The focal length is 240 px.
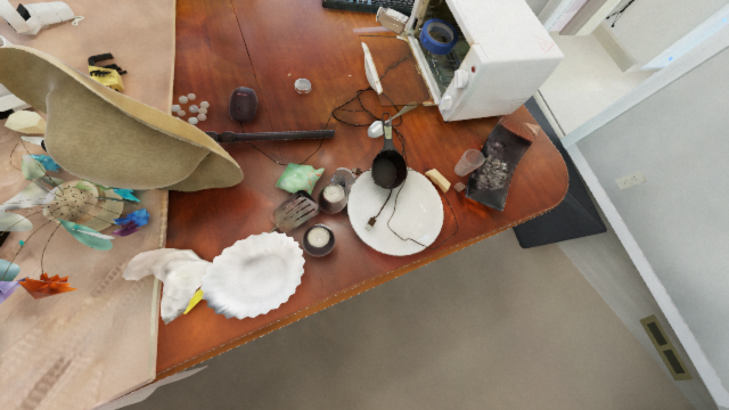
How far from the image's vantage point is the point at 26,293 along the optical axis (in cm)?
41.2

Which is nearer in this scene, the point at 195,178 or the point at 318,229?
the point at 318,229

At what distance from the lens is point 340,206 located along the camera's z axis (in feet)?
1.65

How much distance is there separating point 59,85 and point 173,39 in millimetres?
450

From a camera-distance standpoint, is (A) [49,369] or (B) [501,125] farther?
(B) [501,125]

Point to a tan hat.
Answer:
(152,148)

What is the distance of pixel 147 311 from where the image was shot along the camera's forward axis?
42.8 centimetres

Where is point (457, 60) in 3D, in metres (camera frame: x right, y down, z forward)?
(0.282, -0.437, 0.728)

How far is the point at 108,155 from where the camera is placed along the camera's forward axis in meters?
0.35

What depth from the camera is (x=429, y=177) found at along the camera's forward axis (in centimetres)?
61.7

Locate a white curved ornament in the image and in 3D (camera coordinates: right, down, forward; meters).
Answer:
(179, 278), at (-0.306, 0.121, 0.396)

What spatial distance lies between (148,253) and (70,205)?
149mm

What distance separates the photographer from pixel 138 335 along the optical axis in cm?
41.3

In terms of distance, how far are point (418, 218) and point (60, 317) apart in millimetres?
682

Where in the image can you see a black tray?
(489, 174)

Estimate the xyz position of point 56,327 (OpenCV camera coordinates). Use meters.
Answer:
(-0.516, 0.205, 0.401)

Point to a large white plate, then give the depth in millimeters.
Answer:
(423,223), 560 millimeters

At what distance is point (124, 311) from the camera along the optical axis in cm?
42.3

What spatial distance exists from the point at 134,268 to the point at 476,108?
2.673 feet

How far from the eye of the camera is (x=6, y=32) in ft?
1.95
